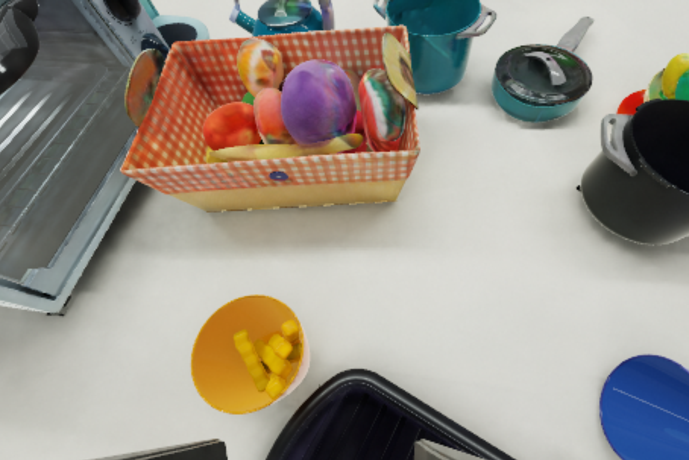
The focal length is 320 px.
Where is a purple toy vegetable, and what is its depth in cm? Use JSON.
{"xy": [327, 91], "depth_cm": 28.0}
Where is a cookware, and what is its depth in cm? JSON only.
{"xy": [568, 72], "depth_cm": 39.0}
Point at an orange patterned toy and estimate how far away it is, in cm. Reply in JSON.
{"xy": [251, 59], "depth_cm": 31.7}
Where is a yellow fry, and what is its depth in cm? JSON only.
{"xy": [275, 366], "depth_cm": 24.5}
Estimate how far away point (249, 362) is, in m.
0.252
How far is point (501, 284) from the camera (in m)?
0.306
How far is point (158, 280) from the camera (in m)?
0.333
